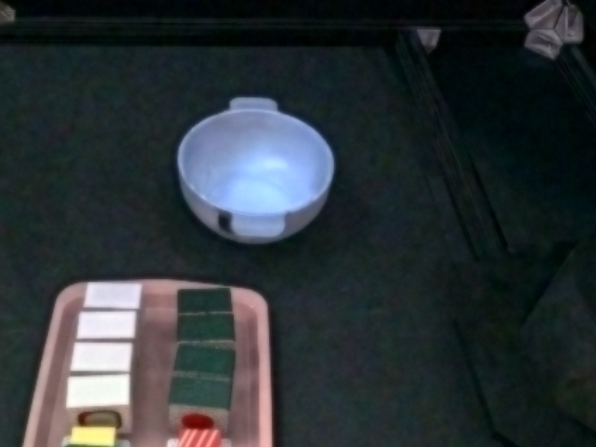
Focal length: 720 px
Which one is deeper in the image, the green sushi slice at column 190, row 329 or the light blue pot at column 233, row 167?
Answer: the light blue pot
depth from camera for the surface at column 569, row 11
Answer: 0.783 m
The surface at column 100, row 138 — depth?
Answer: 0.631 m
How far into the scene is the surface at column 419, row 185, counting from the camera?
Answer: 0.636 m
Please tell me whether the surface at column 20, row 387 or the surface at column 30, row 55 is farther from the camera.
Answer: the surface at column 30, row 55
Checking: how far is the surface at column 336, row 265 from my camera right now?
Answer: 0.561 m
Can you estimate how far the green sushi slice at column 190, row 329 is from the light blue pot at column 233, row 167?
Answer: 0.193 m
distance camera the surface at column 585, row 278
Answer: 0.421 m
